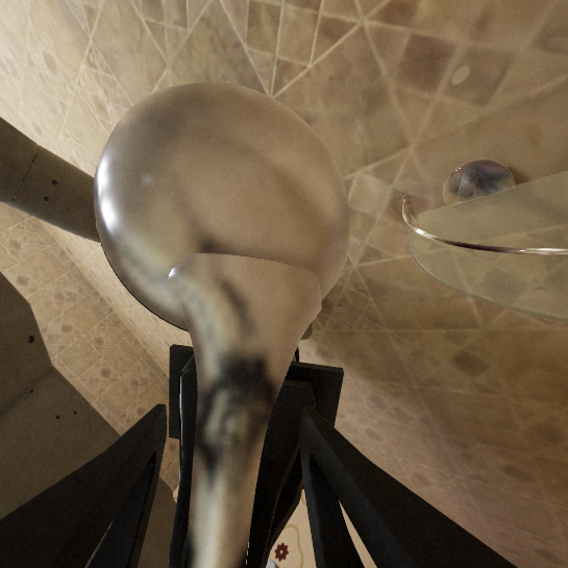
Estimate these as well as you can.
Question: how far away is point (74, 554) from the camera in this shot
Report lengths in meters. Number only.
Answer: 0.045

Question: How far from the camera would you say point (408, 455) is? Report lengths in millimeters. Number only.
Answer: 863

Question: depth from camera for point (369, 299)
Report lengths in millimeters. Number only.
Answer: 614

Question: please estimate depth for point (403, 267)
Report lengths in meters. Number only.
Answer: 0.538

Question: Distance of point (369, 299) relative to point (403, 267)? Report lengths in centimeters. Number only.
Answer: 10.0

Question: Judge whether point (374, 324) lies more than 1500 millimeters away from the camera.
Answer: Nope

